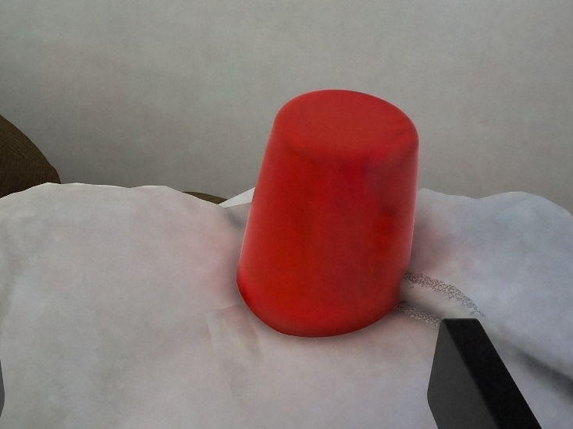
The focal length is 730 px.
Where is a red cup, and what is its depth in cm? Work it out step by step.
Location: (336, 247)
Edges: (307, 337), (359, 92)
Size in the image = √((359 - 307)² + (337 - 92)²) = 250 px
True size ≈ 10.1 cm
Distance from the camera = focal length · true size / size in the image = 730 · 10.1 / 250 = 29.5 cm
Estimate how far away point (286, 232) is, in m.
0.282
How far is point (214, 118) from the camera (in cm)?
56.7
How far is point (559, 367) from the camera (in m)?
0.266
